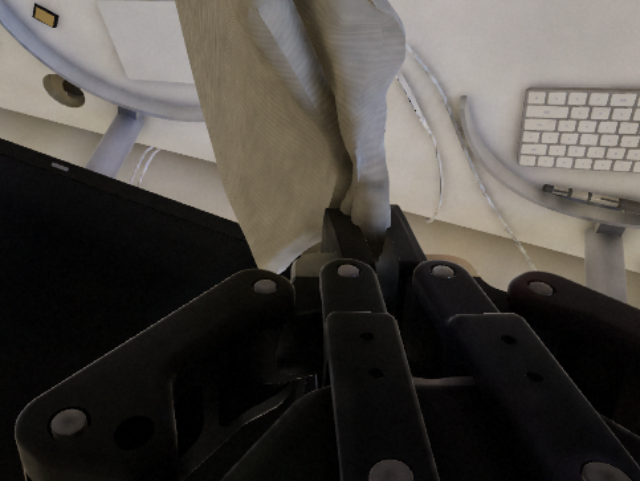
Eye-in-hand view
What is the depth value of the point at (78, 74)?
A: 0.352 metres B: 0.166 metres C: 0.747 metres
C: 0.747 metres
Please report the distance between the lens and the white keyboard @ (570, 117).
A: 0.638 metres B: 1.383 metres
A: 0.638 metres
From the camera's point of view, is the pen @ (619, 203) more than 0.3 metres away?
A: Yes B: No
A: Yes
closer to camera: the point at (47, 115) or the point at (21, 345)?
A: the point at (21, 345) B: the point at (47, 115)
A: the point at (21, 345)
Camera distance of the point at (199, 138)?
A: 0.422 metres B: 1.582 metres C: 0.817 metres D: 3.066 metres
C: 0.817 metres
